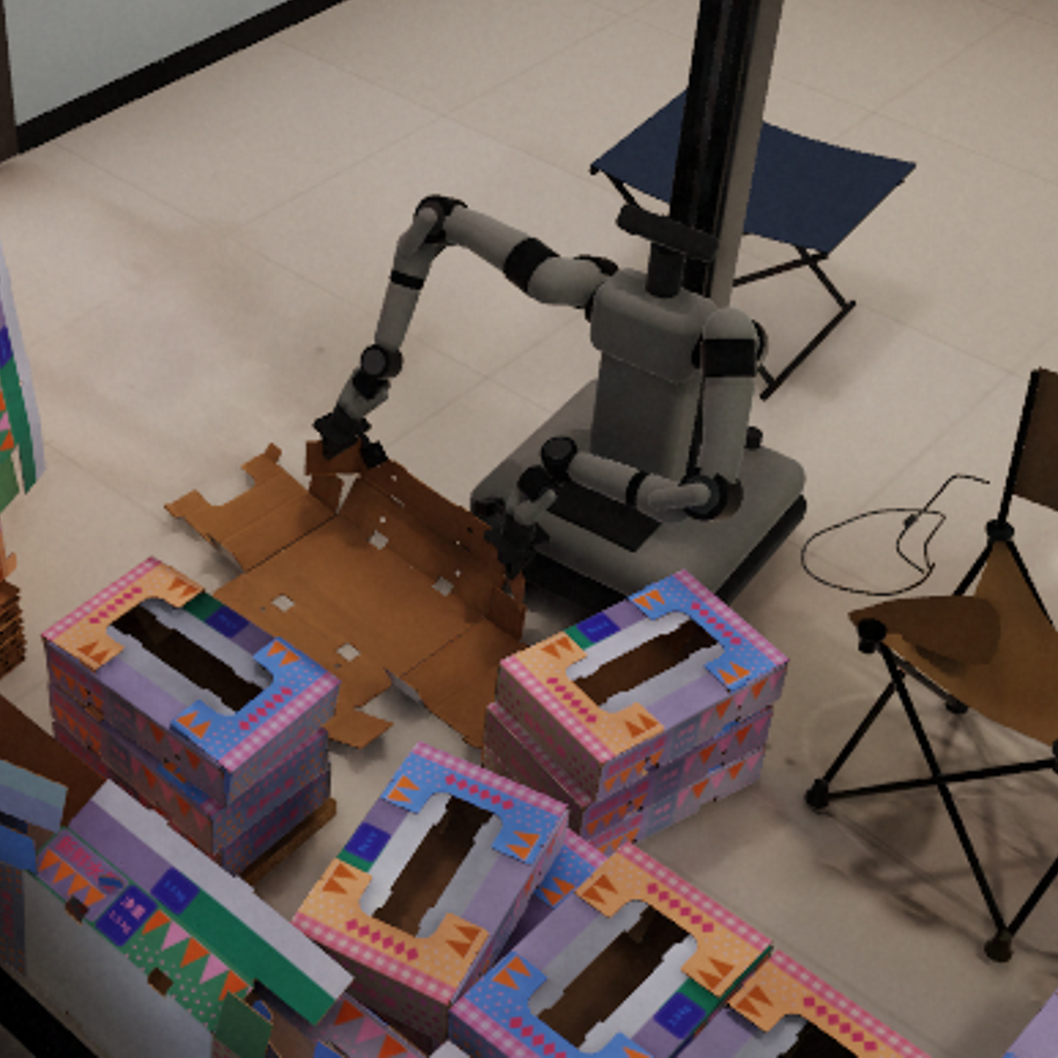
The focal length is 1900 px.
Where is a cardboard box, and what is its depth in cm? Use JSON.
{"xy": [586, 709], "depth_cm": 292.9}
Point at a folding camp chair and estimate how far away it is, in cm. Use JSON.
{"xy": [1032, 682], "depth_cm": 296.3}
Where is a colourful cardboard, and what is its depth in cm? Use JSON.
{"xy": [132, 969], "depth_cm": 261.2}
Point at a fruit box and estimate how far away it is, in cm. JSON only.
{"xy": [594, 821], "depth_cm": 294.1}
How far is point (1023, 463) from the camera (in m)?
2.969
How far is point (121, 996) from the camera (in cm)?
266.7
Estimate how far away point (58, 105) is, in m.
4.818
